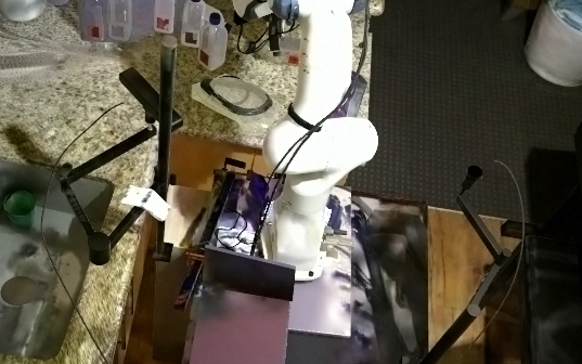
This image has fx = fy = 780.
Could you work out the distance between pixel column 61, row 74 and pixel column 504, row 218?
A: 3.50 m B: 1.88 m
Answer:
B
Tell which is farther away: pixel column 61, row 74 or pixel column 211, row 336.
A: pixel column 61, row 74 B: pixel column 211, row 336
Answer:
A
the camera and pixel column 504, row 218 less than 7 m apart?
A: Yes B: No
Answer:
A
